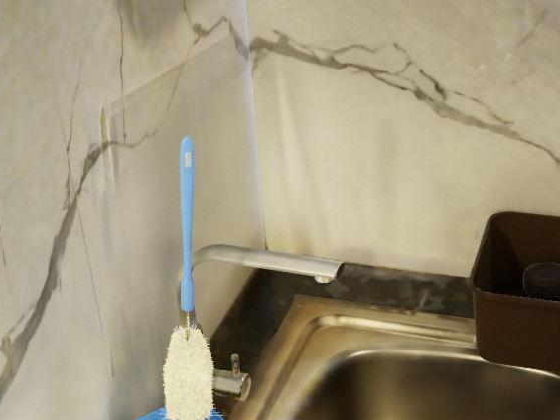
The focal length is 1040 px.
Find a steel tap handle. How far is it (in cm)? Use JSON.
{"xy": [232, 381], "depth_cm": 108.5}
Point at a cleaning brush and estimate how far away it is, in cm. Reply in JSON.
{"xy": [193, 398], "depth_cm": 92.4}
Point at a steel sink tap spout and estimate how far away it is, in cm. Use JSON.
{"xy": [277, 261], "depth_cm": 96.8}
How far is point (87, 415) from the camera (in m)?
0.980
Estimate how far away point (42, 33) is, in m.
0.814
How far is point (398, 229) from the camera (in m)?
1.341
